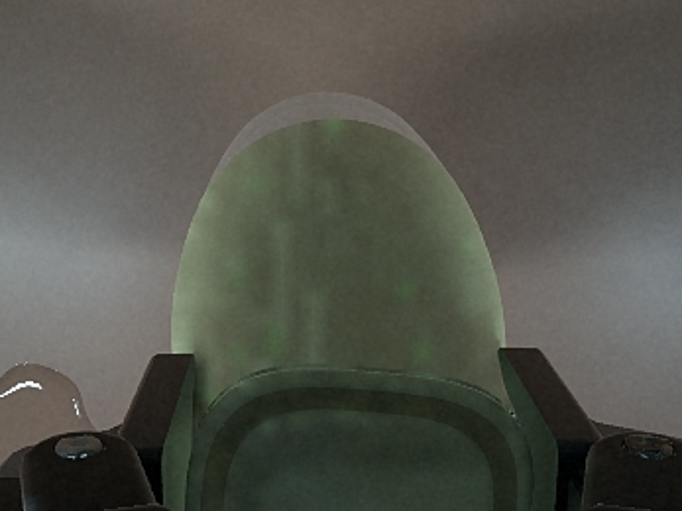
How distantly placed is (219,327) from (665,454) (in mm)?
63

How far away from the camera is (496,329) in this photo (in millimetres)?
162

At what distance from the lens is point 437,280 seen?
0.508ft

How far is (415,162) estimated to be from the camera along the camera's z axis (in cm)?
22.9

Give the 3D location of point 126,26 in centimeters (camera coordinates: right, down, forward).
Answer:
(-6.7, -7.2, 33.5)

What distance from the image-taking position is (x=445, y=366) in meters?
0.12

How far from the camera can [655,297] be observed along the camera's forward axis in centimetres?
36.0

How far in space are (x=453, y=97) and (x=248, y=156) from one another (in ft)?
0.40

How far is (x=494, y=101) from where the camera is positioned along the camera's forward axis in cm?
34.4

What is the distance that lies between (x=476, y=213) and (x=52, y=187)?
0.14 m

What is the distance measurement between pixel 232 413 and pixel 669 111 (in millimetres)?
266

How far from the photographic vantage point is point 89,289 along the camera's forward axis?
35.3 cm

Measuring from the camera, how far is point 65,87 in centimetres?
33.8

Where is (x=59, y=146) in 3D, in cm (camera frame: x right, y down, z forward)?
(-9.1, -3.5, 34.2)

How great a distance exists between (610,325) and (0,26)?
0.22 metres

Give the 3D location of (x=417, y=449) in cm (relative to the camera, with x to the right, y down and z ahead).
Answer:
(0.9, 2.2, 11.8)

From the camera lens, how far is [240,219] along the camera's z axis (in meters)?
0.19

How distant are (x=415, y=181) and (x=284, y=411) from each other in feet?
0.32
